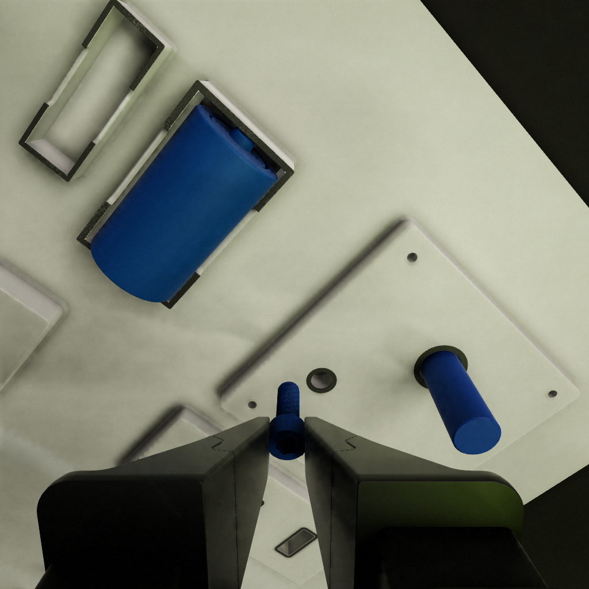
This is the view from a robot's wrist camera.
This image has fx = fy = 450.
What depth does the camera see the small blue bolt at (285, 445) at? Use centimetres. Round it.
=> 15
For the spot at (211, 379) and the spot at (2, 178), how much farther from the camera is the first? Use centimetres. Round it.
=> 4
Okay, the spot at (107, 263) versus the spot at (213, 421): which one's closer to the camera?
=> spot at (107, 263)
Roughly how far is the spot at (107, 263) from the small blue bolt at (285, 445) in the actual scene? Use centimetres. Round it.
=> 8
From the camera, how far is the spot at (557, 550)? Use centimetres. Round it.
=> 26
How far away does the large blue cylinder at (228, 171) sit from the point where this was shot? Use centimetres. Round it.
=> 13
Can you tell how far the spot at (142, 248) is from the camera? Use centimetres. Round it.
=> 14
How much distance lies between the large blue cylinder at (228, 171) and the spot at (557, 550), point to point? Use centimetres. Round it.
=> 28
